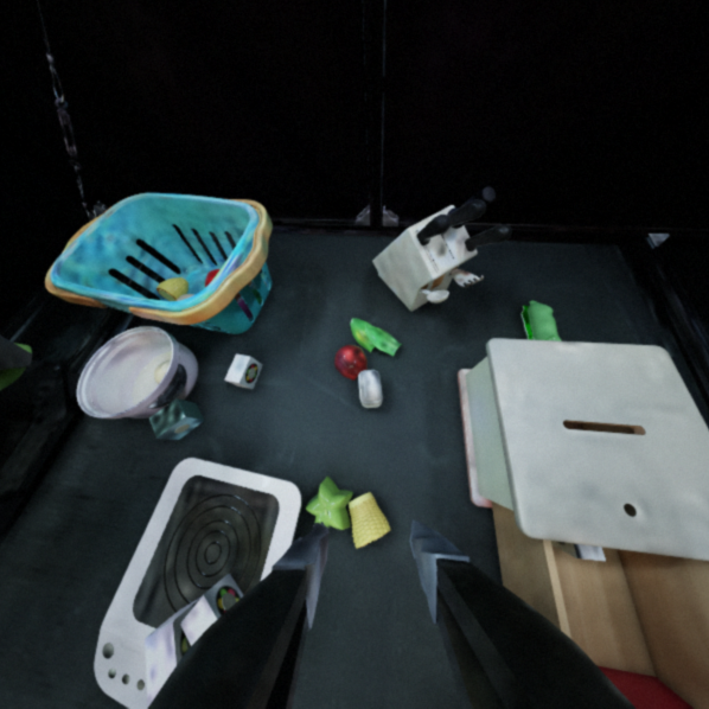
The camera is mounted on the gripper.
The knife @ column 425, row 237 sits 9.6 inches from the gripper's fingertips.
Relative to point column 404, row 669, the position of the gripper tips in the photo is higher.
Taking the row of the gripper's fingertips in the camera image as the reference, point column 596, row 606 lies below it.
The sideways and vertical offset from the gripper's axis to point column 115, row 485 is 12.1 inches to the left and 4.4 inches down.
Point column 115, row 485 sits 14.5 inches from the gripper's fingertips.
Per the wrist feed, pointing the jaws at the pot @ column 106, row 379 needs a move up.
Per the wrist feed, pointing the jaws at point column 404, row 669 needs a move down.
